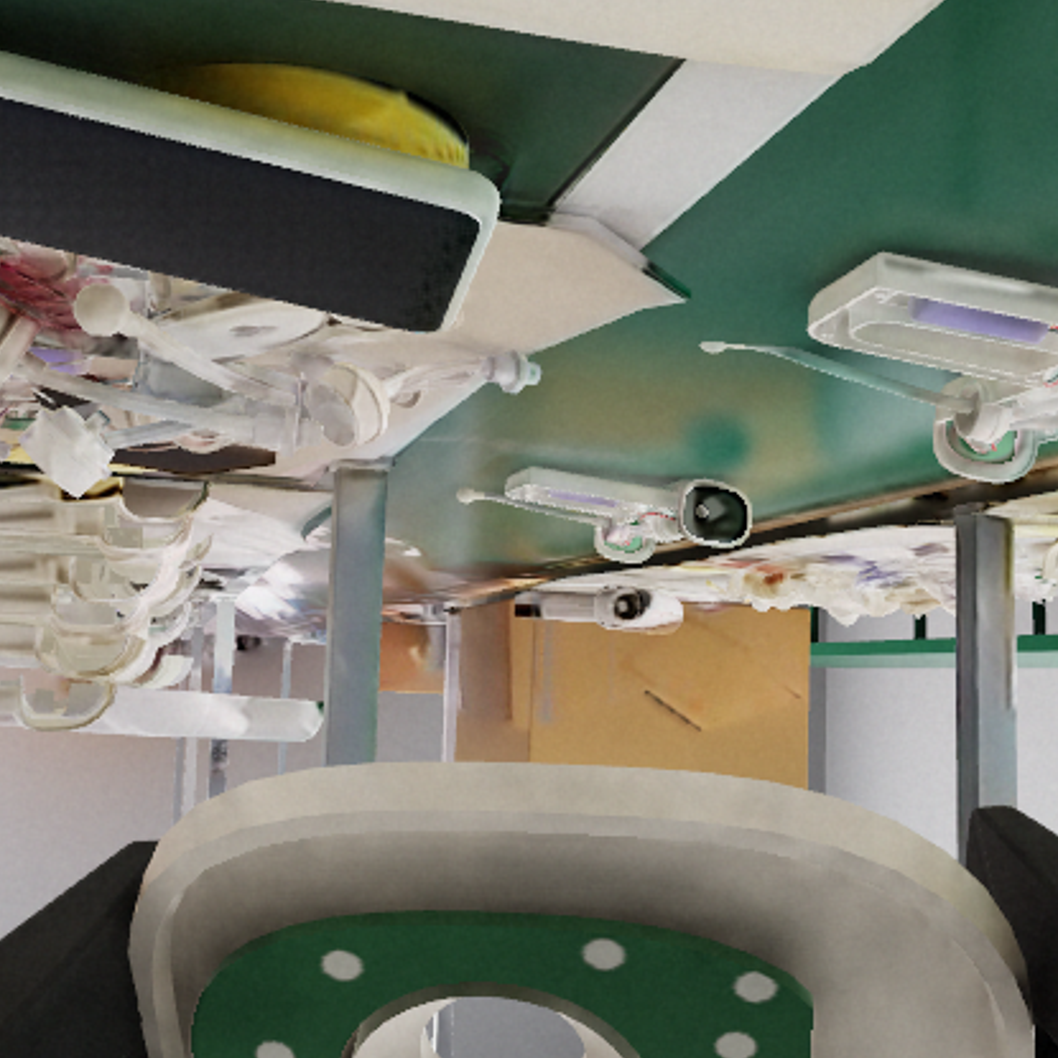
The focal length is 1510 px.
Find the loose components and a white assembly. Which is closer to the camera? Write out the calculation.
Loose components: at (26, 294), depth: about 48.9 cm
White assembly: at (954, 319), depth: about 55.8 cm
Depths: 48.9 < 55.8
Closer: loose components
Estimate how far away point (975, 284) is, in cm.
54.5
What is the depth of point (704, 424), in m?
0.915
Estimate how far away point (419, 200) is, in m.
0.327
